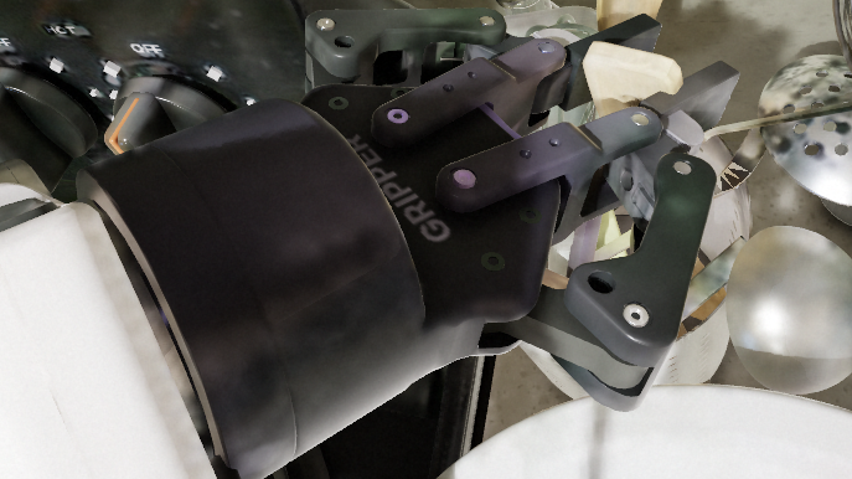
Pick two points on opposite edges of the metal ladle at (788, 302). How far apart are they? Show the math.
Actual span ≈ 5.2 cm
Endpoints: (742, 363), (835, 243)
Span in pixels = √((835 - 742)² + (363 - 243)²) = 152 px
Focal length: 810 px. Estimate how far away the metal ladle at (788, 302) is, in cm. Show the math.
Distance = focal length · actual span / span in pixels = 810 · 5.2 / 152 = 27.7 cm
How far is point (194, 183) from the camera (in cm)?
15.1
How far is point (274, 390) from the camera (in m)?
0.144
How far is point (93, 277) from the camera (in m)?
0.086
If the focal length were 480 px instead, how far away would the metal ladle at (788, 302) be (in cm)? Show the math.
Distance = focal length · actual span / span in pixels = 480 · 5.2 / 152 = 16.4 cm
